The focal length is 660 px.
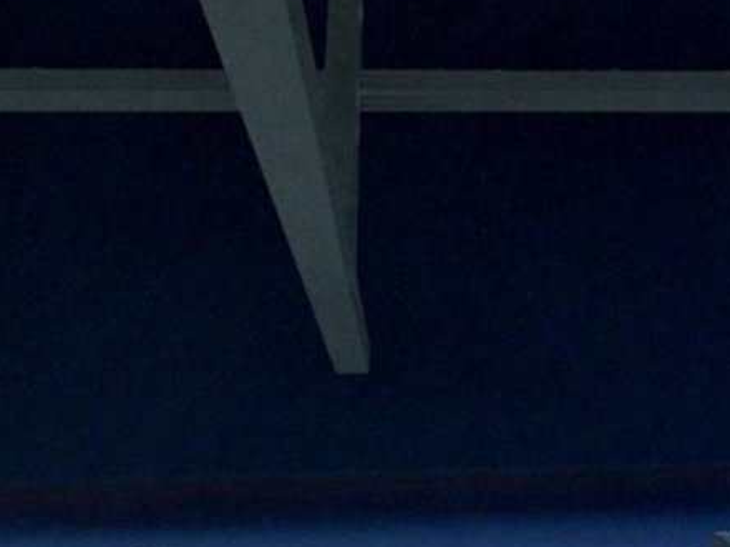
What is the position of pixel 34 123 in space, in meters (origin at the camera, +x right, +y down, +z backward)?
(-0.460, -0.209, -1.016)

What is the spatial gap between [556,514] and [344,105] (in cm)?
51.0

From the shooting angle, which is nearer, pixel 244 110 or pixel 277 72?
pixel 277 72

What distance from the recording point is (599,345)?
0.80 metres

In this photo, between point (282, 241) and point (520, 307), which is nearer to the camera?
point (520, 307)

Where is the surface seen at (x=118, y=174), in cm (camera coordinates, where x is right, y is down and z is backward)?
(-33.2, -13.2, -96.6)

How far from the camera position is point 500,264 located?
33.84 inches

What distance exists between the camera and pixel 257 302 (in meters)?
0.86

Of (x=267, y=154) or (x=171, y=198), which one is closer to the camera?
(x=267, y=154)

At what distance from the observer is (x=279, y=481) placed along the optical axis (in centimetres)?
75.5

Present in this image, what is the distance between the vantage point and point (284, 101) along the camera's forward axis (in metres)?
0.38

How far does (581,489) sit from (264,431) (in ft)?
1.23

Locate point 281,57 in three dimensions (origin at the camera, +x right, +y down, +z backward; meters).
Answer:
(-0.041, -0.110, -0.354)

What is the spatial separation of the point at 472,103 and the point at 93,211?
20.78 inches

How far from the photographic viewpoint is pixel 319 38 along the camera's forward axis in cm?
106.0

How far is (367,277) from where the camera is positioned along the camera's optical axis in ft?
2.84

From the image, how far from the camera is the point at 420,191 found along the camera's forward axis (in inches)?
36.23

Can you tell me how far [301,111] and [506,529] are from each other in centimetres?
53.0

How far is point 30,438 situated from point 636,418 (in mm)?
708

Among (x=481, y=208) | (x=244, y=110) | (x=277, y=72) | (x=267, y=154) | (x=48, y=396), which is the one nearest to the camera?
(x=277, y=72)

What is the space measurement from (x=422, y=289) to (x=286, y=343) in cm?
18.4

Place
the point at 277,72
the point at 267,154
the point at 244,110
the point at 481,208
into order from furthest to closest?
1. the point at 481,208
2. the point at 267,154
3. the point at 244,110
4. the point at 277,72

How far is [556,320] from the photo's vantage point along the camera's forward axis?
81.7cm
